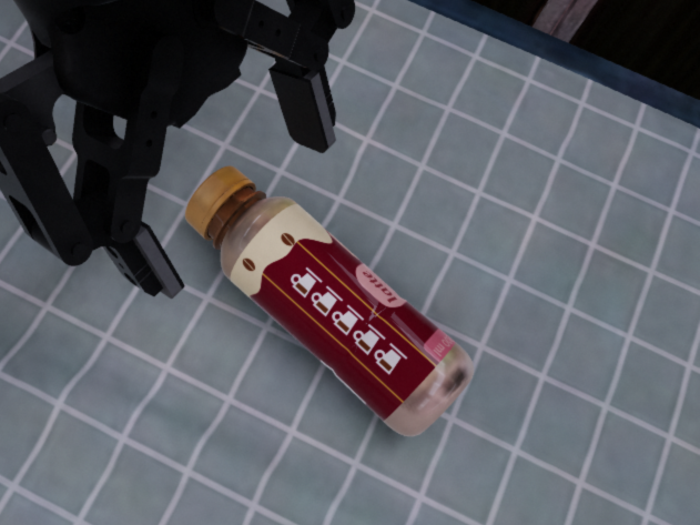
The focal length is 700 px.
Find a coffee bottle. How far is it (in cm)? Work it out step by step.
Position in the image: (272, 268)
Edge pixels: (225, 202), (448, 408)
Apparent size = √((448 − 225)² + (408 − 202)²) = 304 px
True size ≈ 15.5 cm
Distance = focal length × true size / apparent size = 700 × 15.5 / 304 = 35.7 cm
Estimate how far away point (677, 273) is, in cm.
42.5
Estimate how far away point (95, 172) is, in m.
0.241
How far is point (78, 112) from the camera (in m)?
0.235
